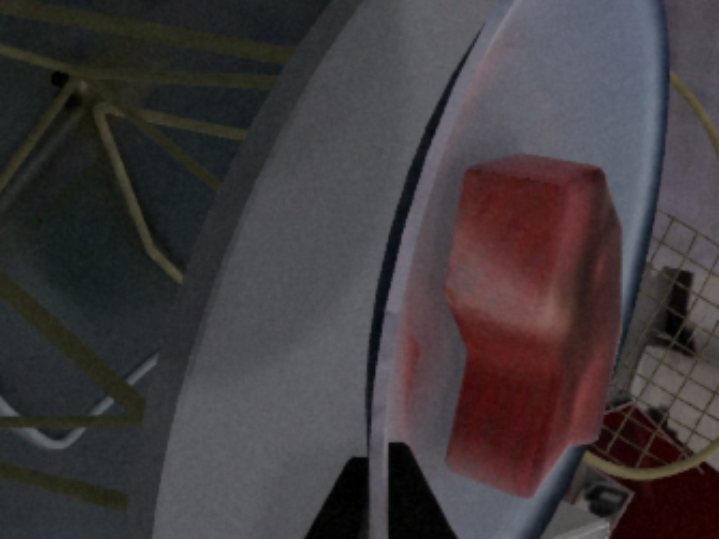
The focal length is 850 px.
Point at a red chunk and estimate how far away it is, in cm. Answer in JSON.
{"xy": [531, 310], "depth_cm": 15.9}
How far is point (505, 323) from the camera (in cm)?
16.5
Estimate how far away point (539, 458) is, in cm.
17.9
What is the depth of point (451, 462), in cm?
18.8
